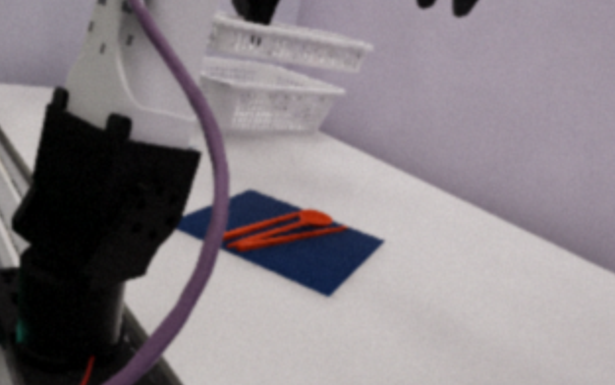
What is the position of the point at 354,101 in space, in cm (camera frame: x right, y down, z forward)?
(9.5, -19.7, 126.0)

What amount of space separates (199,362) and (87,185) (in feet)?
0.559

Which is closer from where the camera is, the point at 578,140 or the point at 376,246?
the point at 376,246

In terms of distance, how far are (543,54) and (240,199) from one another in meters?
0.556

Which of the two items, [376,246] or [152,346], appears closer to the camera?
[152,346]

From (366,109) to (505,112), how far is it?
0.322 m

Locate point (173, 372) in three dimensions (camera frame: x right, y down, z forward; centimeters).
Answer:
(-9.5, 12.7, 36.0)

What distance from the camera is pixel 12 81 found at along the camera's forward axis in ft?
3.437

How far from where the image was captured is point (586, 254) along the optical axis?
885 millimetres

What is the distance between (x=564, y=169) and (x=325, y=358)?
0.638 m

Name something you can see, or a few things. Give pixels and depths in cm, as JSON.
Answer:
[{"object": "white plastic basket", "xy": [224, 99], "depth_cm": 97.8}, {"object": "small white basket", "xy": [305, 38], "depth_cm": 78.4}, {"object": "dark blue napkin", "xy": [329, 270], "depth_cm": 57.8}]

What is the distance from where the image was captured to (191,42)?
11.47 inches

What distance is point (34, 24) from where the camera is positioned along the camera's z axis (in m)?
1.040

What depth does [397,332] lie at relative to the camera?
0.496 meters

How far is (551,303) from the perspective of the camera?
65.5cm

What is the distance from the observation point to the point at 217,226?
19.3 cm

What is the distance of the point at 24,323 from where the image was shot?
288 mm

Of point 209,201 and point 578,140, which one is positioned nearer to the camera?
point 209,201
